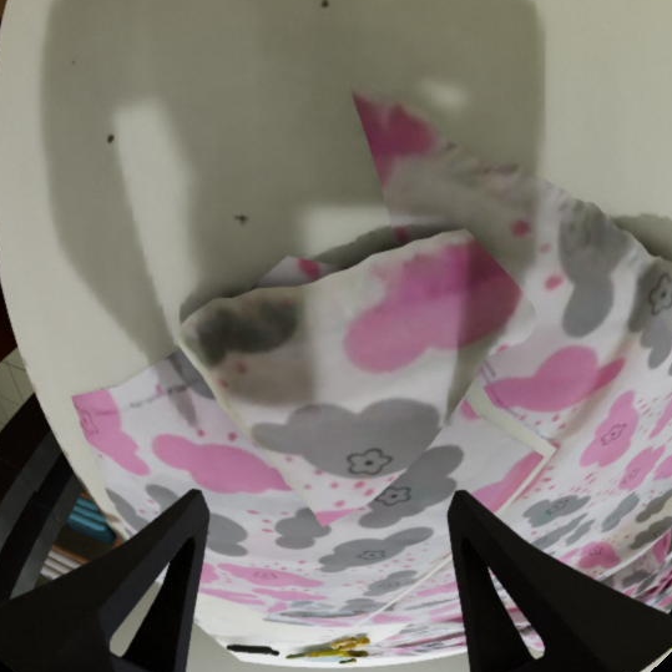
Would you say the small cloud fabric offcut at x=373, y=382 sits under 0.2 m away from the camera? Yes.
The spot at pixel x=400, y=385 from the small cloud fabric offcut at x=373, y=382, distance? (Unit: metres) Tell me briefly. ~0.008 m
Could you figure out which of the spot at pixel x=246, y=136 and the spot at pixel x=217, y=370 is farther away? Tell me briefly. Looks like the spot at pixel x=217, y=370.
